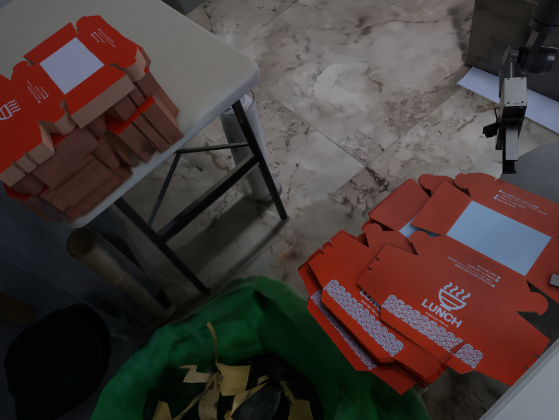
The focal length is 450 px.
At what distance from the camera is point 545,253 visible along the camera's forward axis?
3.140 ft

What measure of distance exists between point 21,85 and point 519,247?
1.137m

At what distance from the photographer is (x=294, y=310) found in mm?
1225

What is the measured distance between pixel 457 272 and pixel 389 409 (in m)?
0.370

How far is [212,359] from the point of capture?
125.6 centimetres

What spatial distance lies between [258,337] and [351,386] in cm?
29.9

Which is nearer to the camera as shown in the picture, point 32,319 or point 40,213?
point 40,213

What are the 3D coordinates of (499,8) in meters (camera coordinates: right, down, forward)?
(0.774, -0.715, 1.662)

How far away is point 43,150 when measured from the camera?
0.862 meters

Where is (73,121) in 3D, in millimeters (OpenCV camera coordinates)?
(-433, -186, 906)

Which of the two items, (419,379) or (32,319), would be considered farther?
(32,319)

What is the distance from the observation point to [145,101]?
0.984 m

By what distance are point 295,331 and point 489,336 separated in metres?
0.468

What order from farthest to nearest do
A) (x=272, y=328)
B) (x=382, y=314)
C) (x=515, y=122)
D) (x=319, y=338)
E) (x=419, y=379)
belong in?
(x=272, y=328)
(x=319, y=338)
(x=515, y=122)
(x=382, y=314)
(x=419, y=379)

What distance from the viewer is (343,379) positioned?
1.080m

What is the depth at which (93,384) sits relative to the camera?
1.441 metres

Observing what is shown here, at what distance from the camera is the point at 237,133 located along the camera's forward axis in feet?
4.858
